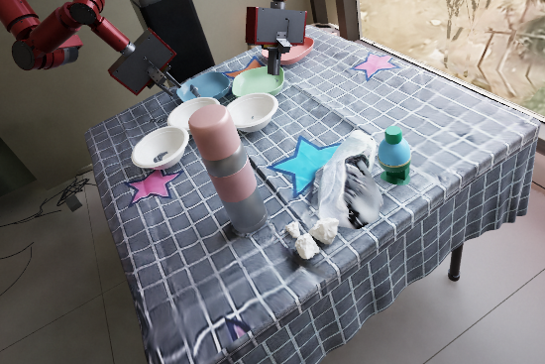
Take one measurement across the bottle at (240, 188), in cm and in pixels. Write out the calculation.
True size ~ 6.5 cm
Edges: (220, 197), (256, 182)
Apparent size = sqrt((256 - 220)**2 + (197 - 182)**2) = 39 px
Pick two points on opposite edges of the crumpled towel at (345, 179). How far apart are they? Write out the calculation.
True size ~ 10.0 cm
Edges: (321, 179), (373, 179)
Apparent size = 373 - 321 = 52 px
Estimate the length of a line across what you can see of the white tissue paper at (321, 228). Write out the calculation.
True size ~ 7.9 cm
Edges: (295, 243), (338, 220)
Apparent size = sqrt((338 - 295)**2 + (243 - 220)**2) = 49 px
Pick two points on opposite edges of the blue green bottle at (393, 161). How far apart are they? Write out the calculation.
True size ~ 5.4 cm
Edges: (378, 161), (411, 161)
Apparent size = 411 - 378 = 33 px
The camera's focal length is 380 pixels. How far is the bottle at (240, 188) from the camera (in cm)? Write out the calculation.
Depth = focal length * true size / apparent size = 380 * 6.5 / 39 = 63.3 cm
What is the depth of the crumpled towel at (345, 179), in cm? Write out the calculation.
Depth = focal length * true size / apparent size = 380 * 10.0 / 52 = 73.1 cm
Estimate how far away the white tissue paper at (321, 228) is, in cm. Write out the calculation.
Depth = focal length * true size / apparent size = 380 * 7.9 / 49 = 61.3 cm
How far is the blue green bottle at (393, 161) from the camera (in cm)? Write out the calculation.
Depth = focal length * true size / apparent size = 380 * 5.4 / 33 = 62.2 cm
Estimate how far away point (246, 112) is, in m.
0.968
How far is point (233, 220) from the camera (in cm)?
67.4
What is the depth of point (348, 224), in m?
0.640
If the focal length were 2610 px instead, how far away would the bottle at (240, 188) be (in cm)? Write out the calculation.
Depth = focal length * true size / apparent size = 2610 * 6.5 / 39 = 435.0 cm
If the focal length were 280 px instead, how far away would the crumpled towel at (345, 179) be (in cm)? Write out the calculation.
Depth = focal length * true size / apparent size = 280 * 10.0 / 52 = 53.8 cm
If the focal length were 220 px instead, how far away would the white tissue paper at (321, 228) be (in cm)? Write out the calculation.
Depth = focal length * true size / apparent size = 220 * 7.9 / 49 = 35.5 cm
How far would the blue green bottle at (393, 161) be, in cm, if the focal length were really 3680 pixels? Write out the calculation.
Depth = focal length * true size / apparent size = 3680 * 5.4 / 33 = 602.2 cm
